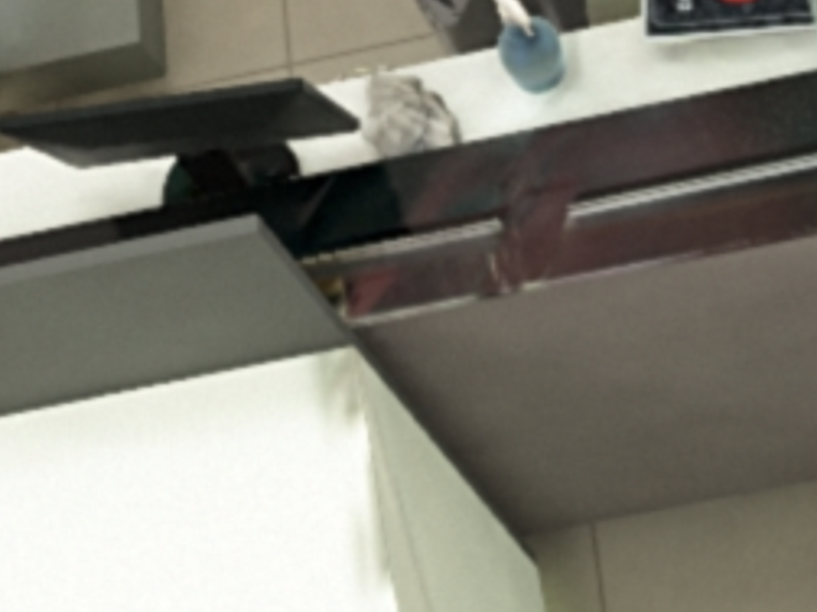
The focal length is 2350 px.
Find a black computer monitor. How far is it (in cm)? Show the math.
Position in the image: (235, 141)
Edges: (65, 163), (360, 122)
Size in pixels = √((360 − 65)² + (163 − 122)²) = 298 px
True size ≈ 45.1 cm
Depth = focal length × true size ÷ size in pixels = 2350 × 45.1 ÷ 298 = 355.7 cm
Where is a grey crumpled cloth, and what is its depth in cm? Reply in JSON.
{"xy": [418, 128], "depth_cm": 360.8}
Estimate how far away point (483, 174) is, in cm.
353.6
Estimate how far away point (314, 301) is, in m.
3.335
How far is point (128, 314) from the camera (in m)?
3.290
